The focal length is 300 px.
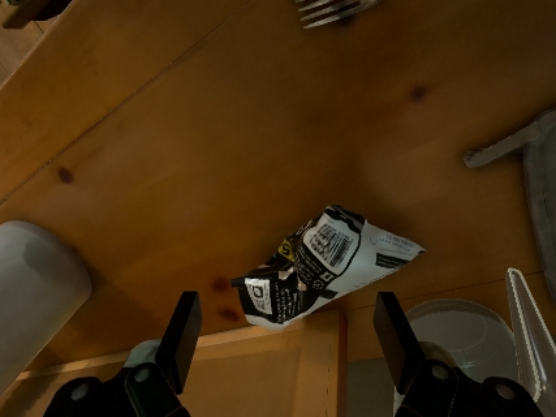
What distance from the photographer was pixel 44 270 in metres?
0.38

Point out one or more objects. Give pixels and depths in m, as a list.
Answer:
- black white packet (366,256): 0.226 m
- silver fork (352,11): 0.204 m

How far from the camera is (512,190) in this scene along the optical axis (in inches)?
9.40

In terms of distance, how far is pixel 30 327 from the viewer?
1.145ft

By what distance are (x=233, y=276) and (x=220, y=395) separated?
0.13 meters

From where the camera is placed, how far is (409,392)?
0.312 ft

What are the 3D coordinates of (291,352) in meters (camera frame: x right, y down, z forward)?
(0.014, 0.159, 0.329)

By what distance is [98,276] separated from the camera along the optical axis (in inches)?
16.92

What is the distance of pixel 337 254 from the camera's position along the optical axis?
217 mm

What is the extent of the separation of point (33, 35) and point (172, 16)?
1.47 metres

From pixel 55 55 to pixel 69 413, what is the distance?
31.1 cm

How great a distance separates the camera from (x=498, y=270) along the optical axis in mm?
275

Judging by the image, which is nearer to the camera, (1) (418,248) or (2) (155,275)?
(1) (418,248)

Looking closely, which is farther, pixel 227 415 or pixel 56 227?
pixel 56 227

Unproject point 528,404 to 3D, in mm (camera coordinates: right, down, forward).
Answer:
(77, 60, 91)

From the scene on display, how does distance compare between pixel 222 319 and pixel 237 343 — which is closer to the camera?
pixel 237 343

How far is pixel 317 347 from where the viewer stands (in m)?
0.32

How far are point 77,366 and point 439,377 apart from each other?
26.63 inches
